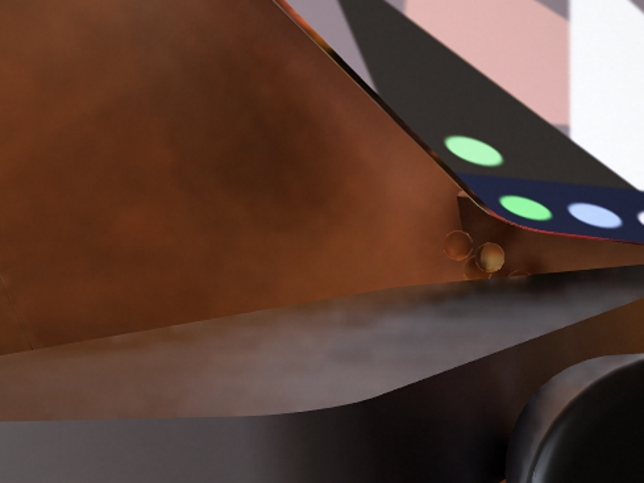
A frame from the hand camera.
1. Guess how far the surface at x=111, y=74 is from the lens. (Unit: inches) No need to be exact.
7
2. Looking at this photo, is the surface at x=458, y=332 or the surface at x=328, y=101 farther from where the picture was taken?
surface at x=328, y=101
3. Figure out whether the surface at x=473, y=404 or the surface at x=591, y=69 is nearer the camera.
surface at x=473, y=404
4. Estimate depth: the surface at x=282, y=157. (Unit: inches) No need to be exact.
8
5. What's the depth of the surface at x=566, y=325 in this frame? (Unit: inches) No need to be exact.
3
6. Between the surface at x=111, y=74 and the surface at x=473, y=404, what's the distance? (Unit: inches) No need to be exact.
5
